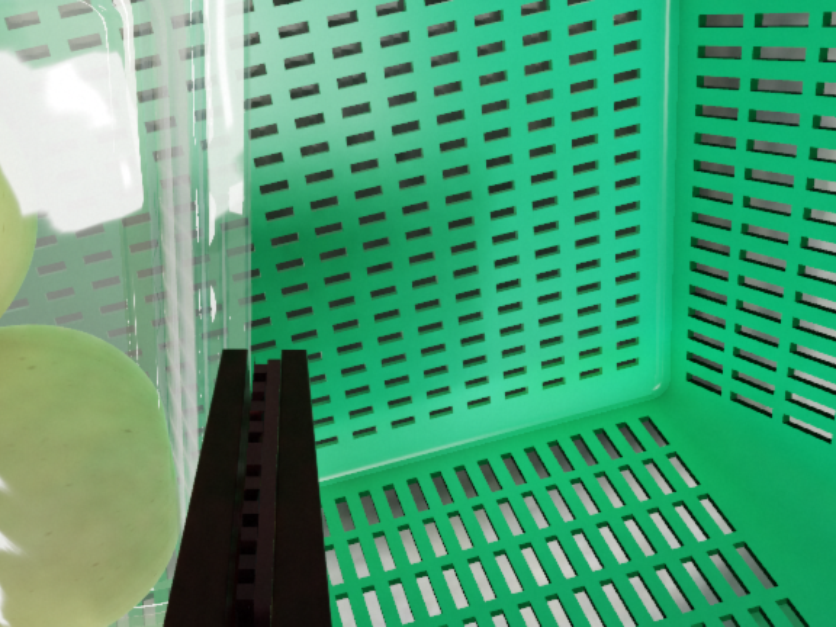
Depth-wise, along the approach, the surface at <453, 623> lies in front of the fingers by 0.8 inches.
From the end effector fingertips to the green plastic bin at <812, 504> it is 6.3 inches.
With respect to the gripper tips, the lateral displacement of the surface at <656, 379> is 4.4 inches right.
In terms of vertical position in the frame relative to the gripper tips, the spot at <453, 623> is further down.
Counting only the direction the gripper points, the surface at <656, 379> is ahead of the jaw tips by 3.6 inches.
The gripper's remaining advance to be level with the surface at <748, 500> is 1.9 inches.
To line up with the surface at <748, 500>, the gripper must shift right.
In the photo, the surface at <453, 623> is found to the right of the gripper.
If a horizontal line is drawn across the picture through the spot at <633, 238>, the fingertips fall below it.
